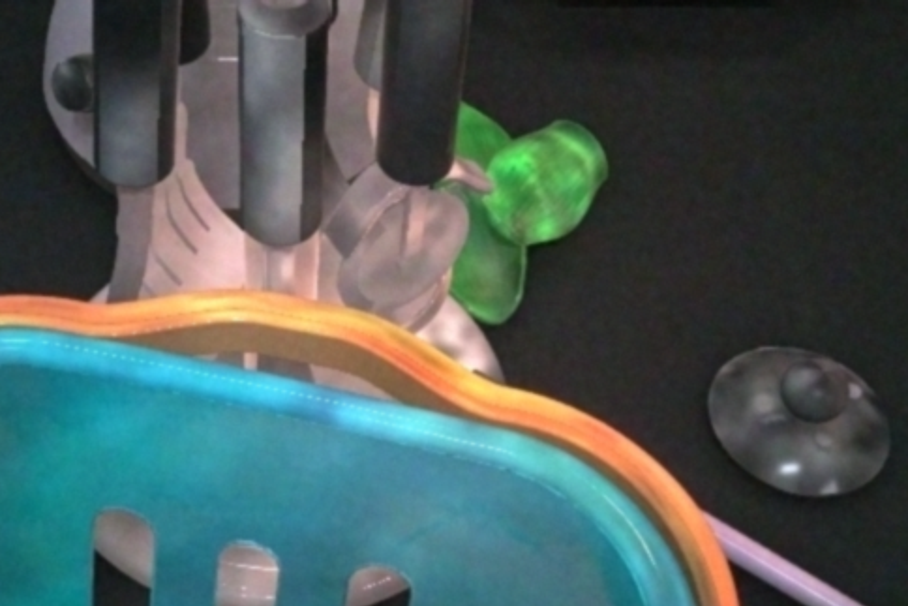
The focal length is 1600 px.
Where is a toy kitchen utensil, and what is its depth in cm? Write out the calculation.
Pixel: (274, 152)
Edges: (240, 148), (324, 148)
Apparent size = 324 - 240 = 84 px
Real size: about 1.8 cm
Distance = focal length * real size / apparent size = 1600 * 1.8 / 84 = 34.3 cm
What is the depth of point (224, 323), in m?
0.338
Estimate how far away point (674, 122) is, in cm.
57.6
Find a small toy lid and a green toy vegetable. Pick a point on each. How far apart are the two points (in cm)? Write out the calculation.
Small toy lid: at (770, 393), depth: about 48.3 cm
Green toy vegetable: at (565, 154), depth: about 53.2 cm
Gap in the image plane: about 9.6 cm
Depth gap = 53.2 - 48.3 = 4.9 cm
Straight-line distance = sqrt(gap in the image plane^2 + depth gap^2) = sqrt(9.6^2 + 4.9^2) = 10.8 cm
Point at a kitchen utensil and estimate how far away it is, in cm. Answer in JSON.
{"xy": [413, 81], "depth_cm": 34.2}
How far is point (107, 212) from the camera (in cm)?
52.3
